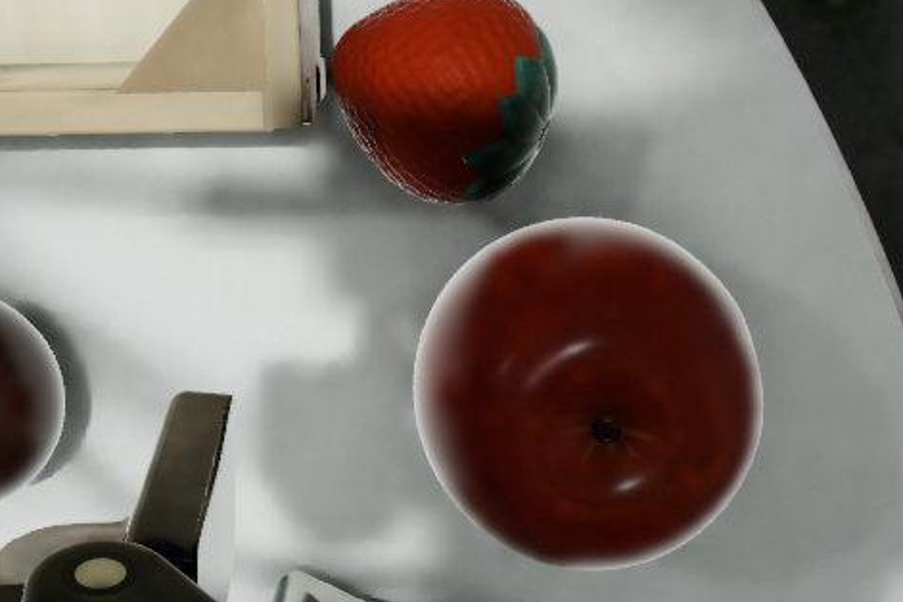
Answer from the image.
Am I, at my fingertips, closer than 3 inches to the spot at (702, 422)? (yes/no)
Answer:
No.
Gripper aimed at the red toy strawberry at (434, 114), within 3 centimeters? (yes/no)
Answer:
Yes.
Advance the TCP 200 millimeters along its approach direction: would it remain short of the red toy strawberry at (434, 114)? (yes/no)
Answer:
No.
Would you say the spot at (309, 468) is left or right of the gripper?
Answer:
left
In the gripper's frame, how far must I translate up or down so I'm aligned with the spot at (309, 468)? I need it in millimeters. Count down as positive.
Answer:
90
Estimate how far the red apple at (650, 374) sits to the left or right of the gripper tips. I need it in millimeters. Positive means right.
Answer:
27
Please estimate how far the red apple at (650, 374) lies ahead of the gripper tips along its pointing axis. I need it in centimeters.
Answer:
9.4
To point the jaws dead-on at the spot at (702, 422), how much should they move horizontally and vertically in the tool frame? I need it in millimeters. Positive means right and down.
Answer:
[37, 43]
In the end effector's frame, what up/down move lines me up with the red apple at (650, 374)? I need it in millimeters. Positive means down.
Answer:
33
